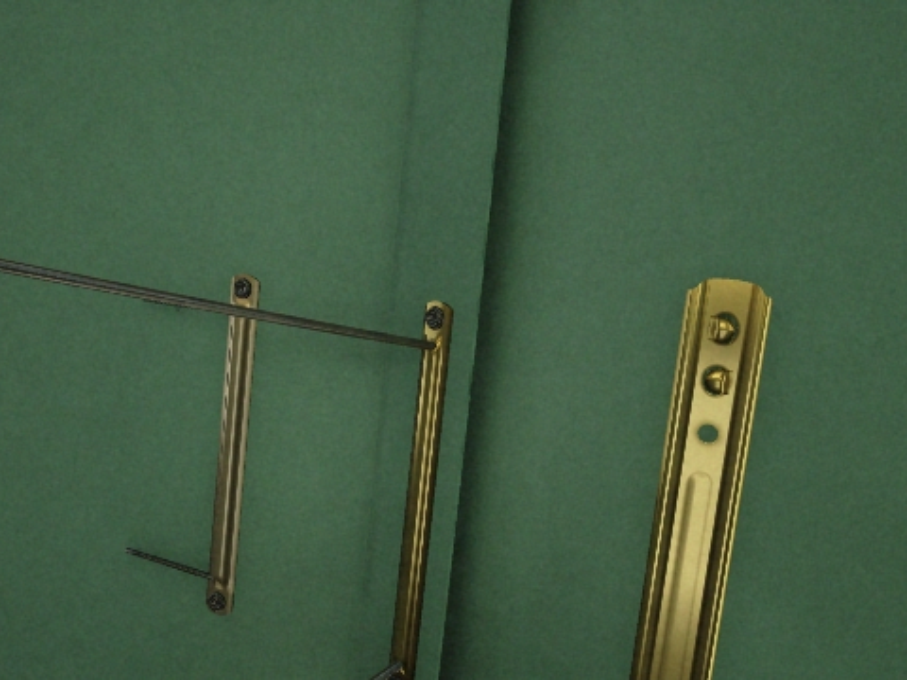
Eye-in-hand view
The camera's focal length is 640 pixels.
<question>Determine the left-right offset of the gold metal clip strip at <688, 578> from the fingertips. Answer in a sentence.</question>
<answer>Taken left-right from the claw, the gold metal clip strip at <688, 578> is located 4.9 centimeters to the right.</answer>
<question>How far ahead of the fingertips, along the approach axis, is the gold metal clip strip at <688, 578>? Answer in a sentence.</question>
<answer>Along where the gripper points, the separation between its tips and the gold metal clip strip at <688, 578> is 5.8 centimeters.</answer>
<question>how far to strafe and how far to raise or lower to aim at pixel <494, 654>
Answer in a sentence.</question>
<answer>The horizontal and vertical correction to target pixel <494, 654> is 0.5 centimeters to the right and 8.8 centimeters down.</answer>
<question>Quick one: depth of pixel <494, 654>? Answer in a sentence.</question>
<answer>The camera is separated from pixel <494, 654> by 16.0 centimeters.</answer>
<question>If the end effector should aim straight at pixel <454, 616>, what in-plane move is needed? Answer in a sentence.</question>
<answer>Aligning the claw with pixel <454, 616> in the gripper's frame takes 0.5 centimeters to the left and 8.1 centimeters down.</answer>
<question>Compute the up-down displacement of the gold metal clip strip at <688, 578> from the gripper's pointing axis in the tool frame. Answer in a sentence.</question>
<answer>From the hand camera's perspective, the gold metal clip strip at <688, 578> is offset from the gripper centerline by 5.8 centimeters down.</answer>
